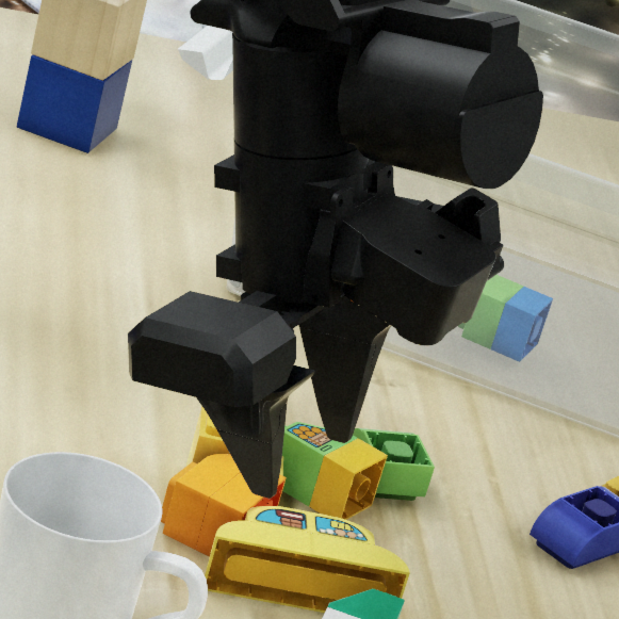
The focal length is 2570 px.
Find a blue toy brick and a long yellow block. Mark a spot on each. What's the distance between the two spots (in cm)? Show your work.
Blue toy brick: at (617, 530), depth ≈ 133.5 cm
Long yellow block: at (266, 547), depth ≈ 122.7 cm
Gap across the image ≈ 18.8 cm
Depth gap = 133.5 - 122.7 = 10.8 cm
Total distance = sqrt(gap across the image^2 + depth gap^2) = sqrt(18.8^2 + 10.8^2) = 21.7 cm
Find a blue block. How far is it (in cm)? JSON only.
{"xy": [68, 123], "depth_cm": 163.5}
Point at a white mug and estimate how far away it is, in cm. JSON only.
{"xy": [93, 553], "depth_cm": 110.5}
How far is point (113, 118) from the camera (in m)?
1.67
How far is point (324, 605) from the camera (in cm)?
124.9
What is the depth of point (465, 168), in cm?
100.3
